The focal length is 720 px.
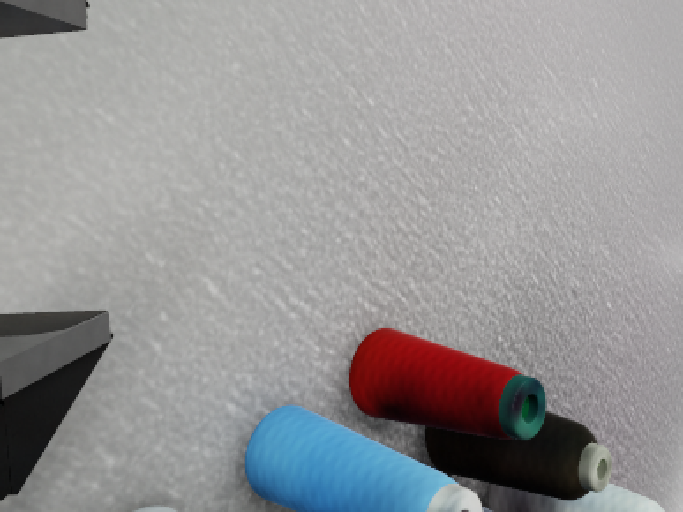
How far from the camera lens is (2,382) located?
120 millimetres

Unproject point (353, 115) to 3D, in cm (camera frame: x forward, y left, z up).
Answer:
(39.1, -0.7, 7.8)

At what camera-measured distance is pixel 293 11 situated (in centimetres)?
35.9

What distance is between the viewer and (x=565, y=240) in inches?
21.33

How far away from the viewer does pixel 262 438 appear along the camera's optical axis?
0.35 meters

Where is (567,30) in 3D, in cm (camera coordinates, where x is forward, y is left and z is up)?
(53.1, -17.5, 17.4)

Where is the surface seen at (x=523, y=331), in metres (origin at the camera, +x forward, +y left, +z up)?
(0.510, -0.129, -0.051)

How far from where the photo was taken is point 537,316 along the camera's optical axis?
52.1cm

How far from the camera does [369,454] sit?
1.035 ft

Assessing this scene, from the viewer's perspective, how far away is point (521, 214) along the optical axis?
1.646 ft

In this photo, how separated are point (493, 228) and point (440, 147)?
75 mm

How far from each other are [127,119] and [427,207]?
19.6 cm

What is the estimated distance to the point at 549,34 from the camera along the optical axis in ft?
1.69

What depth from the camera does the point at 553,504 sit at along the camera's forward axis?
455mm
